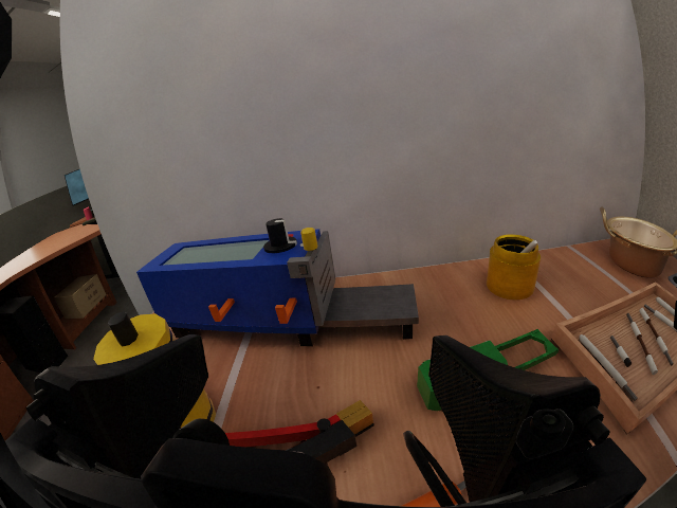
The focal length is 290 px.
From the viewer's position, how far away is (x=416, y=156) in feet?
1.38

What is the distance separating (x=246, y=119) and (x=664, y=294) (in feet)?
2.34

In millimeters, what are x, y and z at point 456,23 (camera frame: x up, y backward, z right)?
(352, -325, 180)

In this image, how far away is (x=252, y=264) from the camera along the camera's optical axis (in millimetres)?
304

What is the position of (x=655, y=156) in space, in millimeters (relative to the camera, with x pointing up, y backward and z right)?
(223, -354, 721)

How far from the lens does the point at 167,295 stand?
341 millimetres

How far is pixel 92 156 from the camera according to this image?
0.40 metres

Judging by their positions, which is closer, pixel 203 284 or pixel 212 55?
pixel 203 284

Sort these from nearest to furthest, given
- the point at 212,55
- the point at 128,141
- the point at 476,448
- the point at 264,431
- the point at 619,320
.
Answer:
the point at 476,448
the point at 264,431
the point at 619,320
the point at 212,55
the point at 128,141

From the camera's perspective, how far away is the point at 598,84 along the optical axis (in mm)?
335

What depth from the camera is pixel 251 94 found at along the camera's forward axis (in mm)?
379

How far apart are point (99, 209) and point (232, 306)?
39.7cm

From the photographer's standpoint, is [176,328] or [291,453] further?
[176,328]

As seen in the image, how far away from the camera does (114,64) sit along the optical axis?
1.093ft

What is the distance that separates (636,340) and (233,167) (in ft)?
2.05

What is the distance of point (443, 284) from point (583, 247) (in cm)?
35.0

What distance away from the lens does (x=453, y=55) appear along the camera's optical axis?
1.145ft

